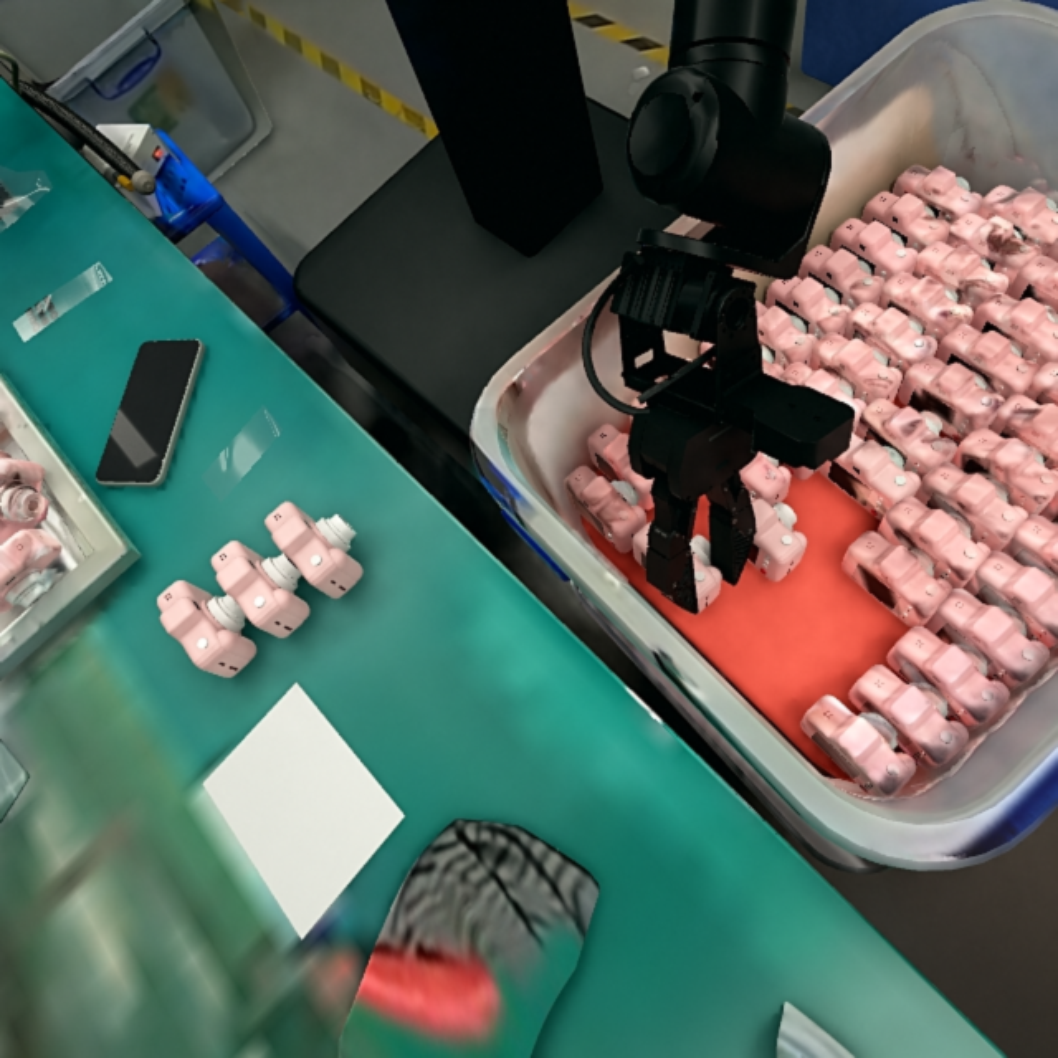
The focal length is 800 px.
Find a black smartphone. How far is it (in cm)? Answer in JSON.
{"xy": [146, 412], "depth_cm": 77.8}
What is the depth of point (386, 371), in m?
1.29
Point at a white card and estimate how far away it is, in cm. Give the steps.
Location: (275, 814)
Edges: (248, 853), (360, 761)
Apparent span = √((360 − 248)² + (853 − 761)²) = 145 px
Actual span ≈ 10.7 cm
Depth = focal length × actual span ÷ apparent span = 800 × 10.7 ÷ 145 = 59.0 cm
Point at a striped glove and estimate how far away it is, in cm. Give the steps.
Location: (511, 901)
Edges: (383, 924), (560, 991)
Apparent span = √((560 − 383)² + (991 − 924)²) = 189 px
Actual span ≈ 12.8 cm
Depth = focal length × actual span ÷ apparent span = 800 × 12.8 ÷ 189 = 54.2 cm
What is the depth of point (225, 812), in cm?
61.6
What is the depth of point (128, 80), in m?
1.73
